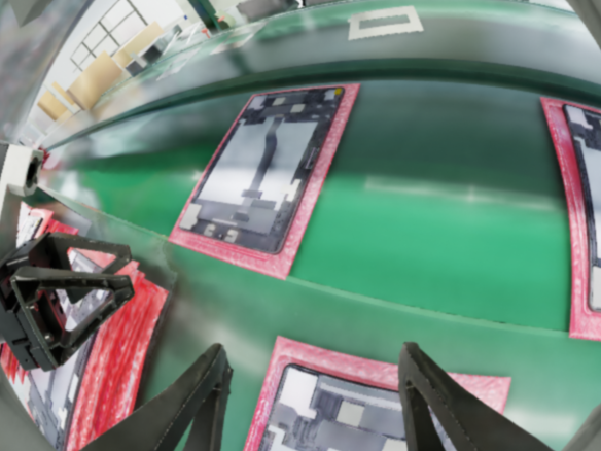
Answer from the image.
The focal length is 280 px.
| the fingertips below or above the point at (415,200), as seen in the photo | below |
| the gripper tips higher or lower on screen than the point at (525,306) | lower |
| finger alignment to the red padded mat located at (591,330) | right by 22.4 centimetres / down by 4.7 centimetres |
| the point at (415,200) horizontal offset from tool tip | right by 9.9 centimetres |
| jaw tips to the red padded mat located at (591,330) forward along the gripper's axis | 1.2 centimetres |
